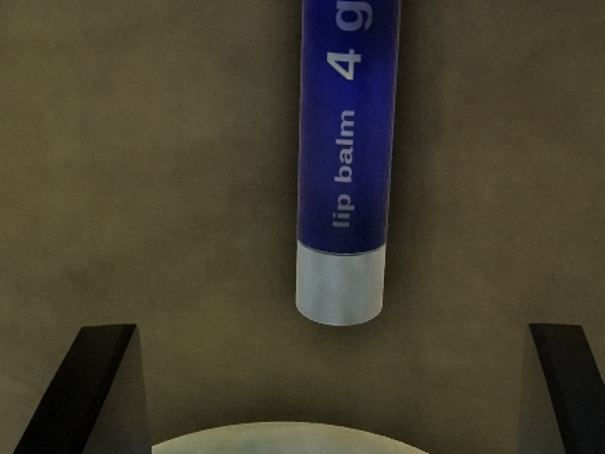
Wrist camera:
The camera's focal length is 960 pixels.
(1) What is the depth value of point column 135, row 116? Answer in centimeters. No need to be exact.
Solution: The depth is 18 cm.
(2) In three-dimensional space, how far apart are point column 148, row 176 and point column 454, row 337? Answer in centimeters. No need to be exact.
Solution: I'd say 7 cm.
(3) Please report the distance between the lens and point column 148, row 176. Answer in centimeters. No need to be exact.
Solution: About 19 cm.
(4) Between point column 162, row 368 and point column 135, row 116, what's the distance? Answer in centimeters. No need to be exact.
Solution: About 5 cm apart.
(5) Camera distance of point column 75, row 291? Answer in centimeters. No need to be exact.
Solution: Looks like 20 cm.
